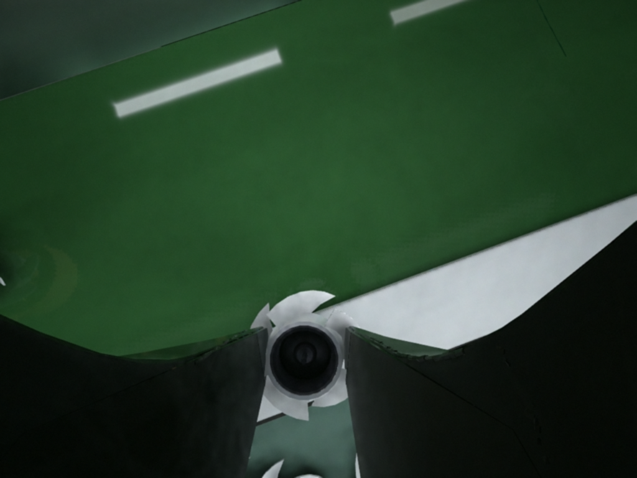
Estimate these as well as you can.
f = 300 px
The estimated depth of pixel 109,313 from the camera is 16.4 cm.
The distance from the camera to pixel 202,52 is 17.9 cm.
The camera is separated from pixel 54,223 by 17.0 cm.
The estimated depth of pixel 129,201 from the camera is 17.1 cm.
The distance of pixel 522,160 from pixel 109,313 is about 24.8 cm.
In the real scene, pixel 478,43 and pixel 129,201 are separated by 22.5 cm, point to point.
